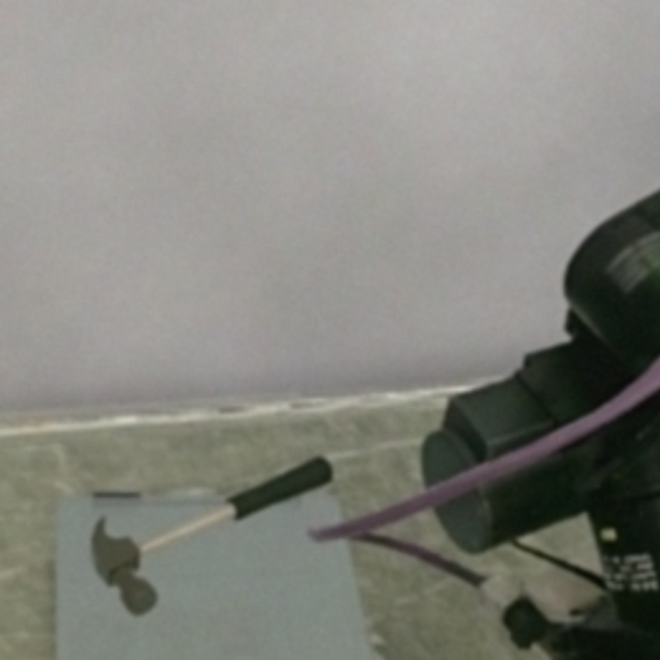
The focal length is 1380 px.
Input: What is the true 3D distance from the hammer near column 118, row 569 to the spot at column 280, row 77 in cm? A rough figure will do.
Output: 32 cm
Input: Need depth of the spot at column 303, row 326 from the camera. [cm] A rough figure will do.
Output: 102 cm
Input: What's the straight distance from the spot at column 549, row 318 over to the spot at column 376, row 600 in cm? A rough figure will do.
Output: 33 cm
Input: How much distance lies between the spot at column 412, row 277 and the spot at column 343, row 166, point to point in cm? A rough figure will do.
Output: 12 cm
Input: Need depth of the hammer near column 118, row 569 from the camera. [cm] A rough figure will do.
Output: 79 cm
